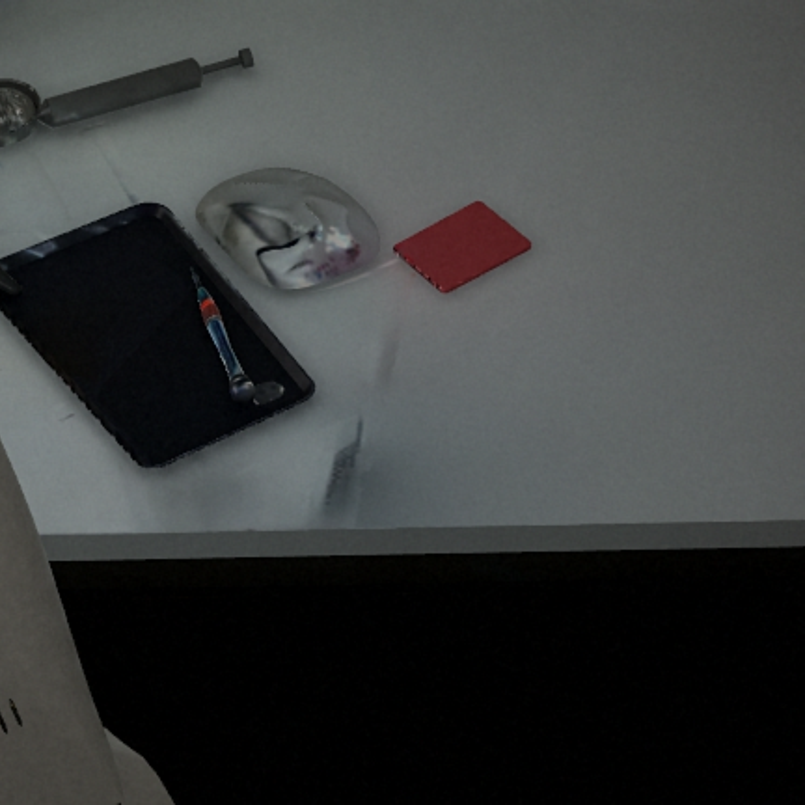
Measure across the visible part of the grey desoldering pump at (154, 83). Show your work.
True size ~ 13.6 cm
Opposite edges: (37, 117), (253, 56)
Apparent size = sqrt((253 - 37)**2 + (117 - 56)**2) = 224 px
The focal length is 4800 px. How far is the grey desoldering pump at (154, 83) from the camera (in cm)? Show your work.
Distance = focal length * true size / apparent size = 4800 * 13.6 / 224 = 291.4 cm
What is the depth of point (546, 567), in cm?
348.6
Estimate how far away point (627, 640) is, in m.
3.511
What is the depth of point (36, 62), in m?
2.934
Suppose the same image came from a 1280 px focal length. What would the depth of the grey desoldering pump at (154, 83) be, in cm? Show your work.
Distance = focal length * true size / apparent size = 1280 * 13.6 / 224 = 77.7 cm
